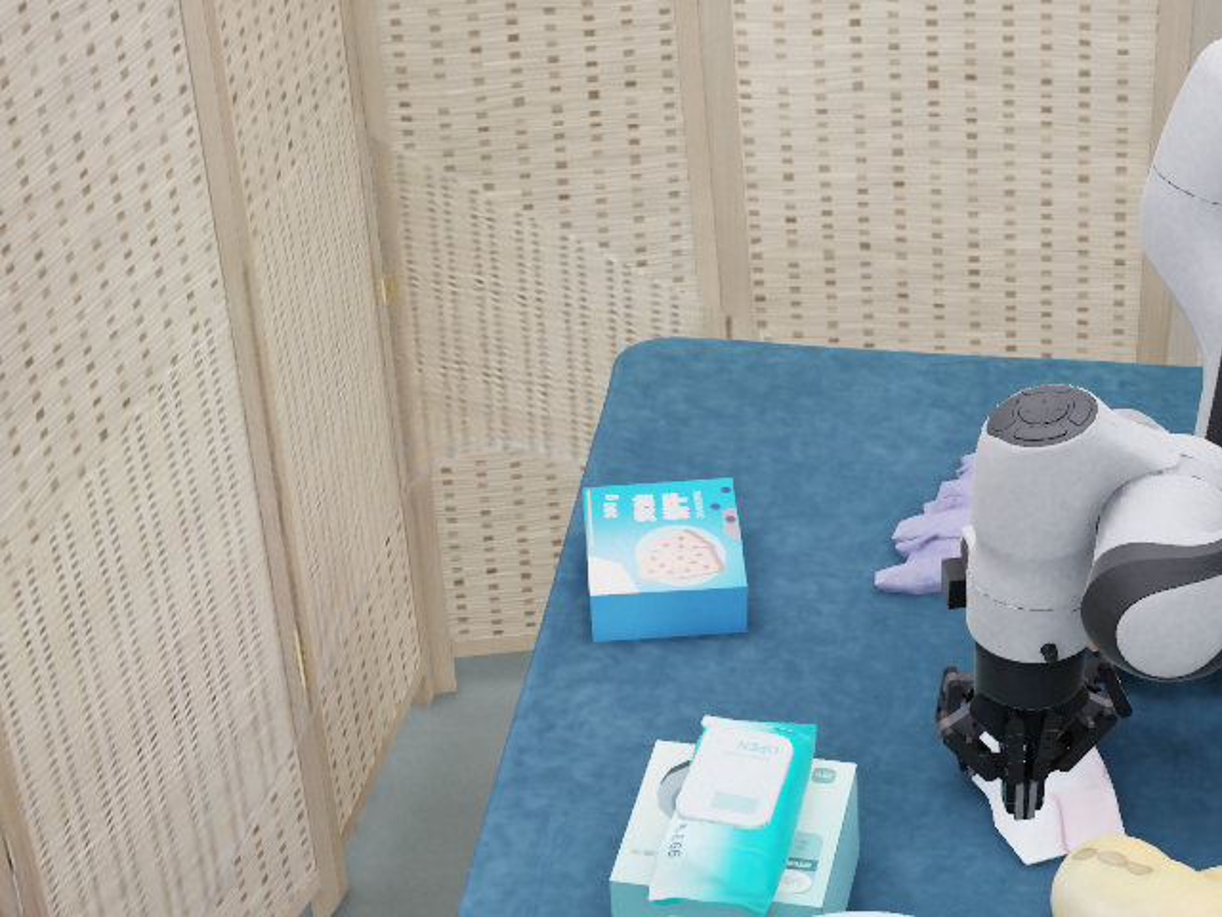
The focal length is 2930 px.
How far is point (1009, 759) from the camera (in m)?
2.02
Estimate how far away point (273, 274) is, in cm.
294.7
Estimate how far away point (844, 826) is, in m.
2.26
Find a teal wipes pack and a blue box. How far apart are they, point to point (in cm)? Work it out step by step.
Teal wipes pack: at (736, 856), depth: about 217.2 cm
Blue box: at (657, 583), depth: about 256.2 cm
Gap across the image: about 19.8 cm
Depth gap = 256.2 - 217.2 = 39.0 cm
Total distance = sqrt(gap across the image^2 + depth gap^2) = sqrt(19.8^2 + 39.0^2) = 43.7 cm
